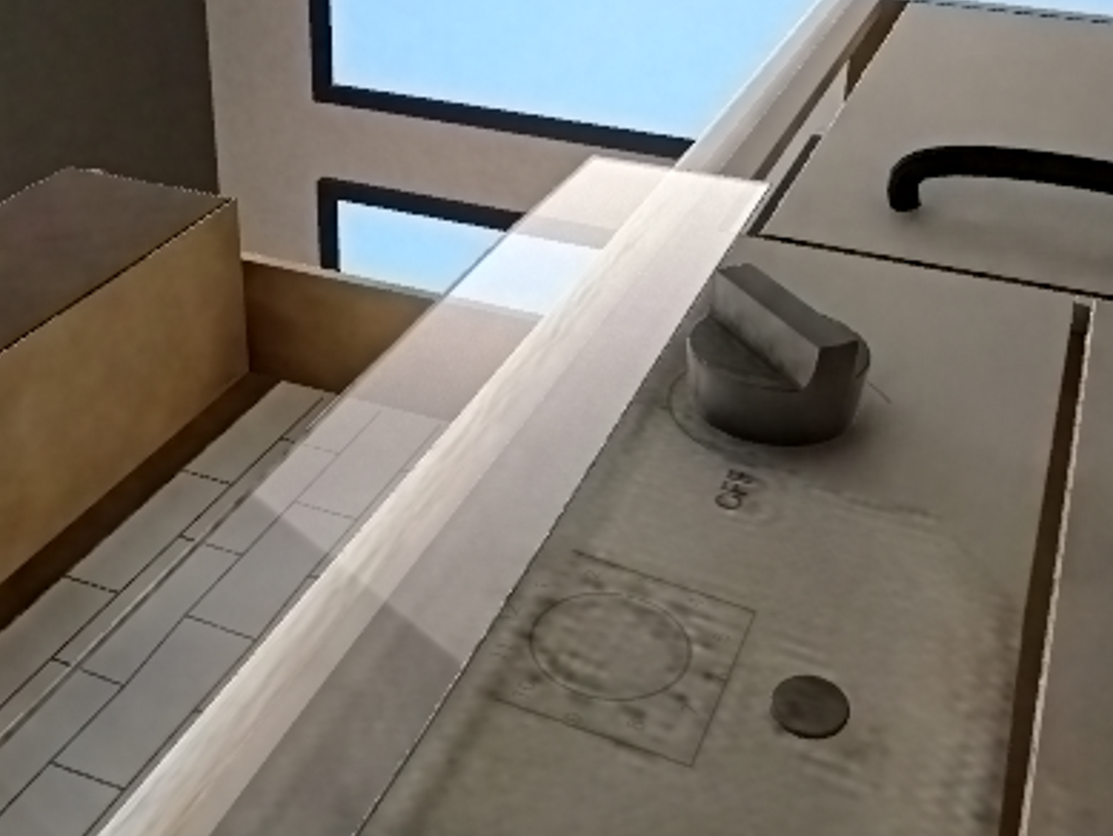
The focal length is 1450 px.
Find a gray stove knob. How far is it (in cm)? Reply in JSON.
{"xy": [756, 347], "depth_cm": 31.5}
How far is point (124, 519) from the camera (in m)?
0.74
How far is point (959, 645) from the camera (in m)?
0.25
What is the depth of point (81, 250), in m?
0.76
